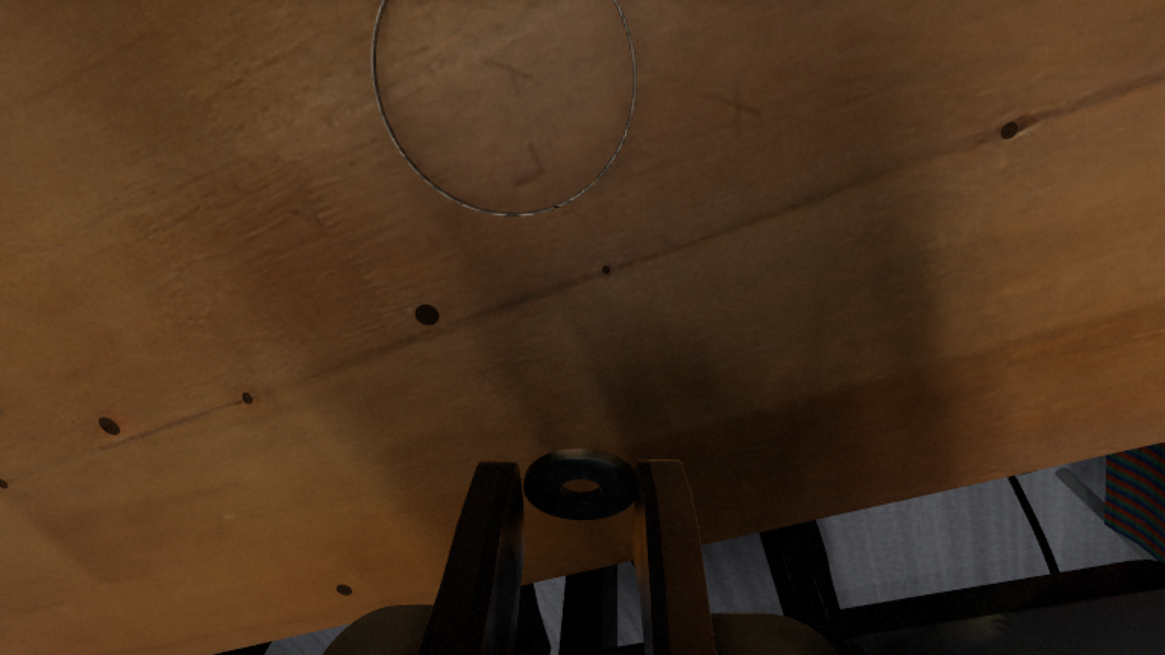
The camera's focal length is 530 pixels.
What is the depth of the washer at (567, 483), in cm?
8.5
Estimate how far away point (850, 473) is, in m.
0.222
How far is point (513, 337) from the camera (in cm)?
20.0
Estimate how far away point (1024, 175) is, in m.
0.164
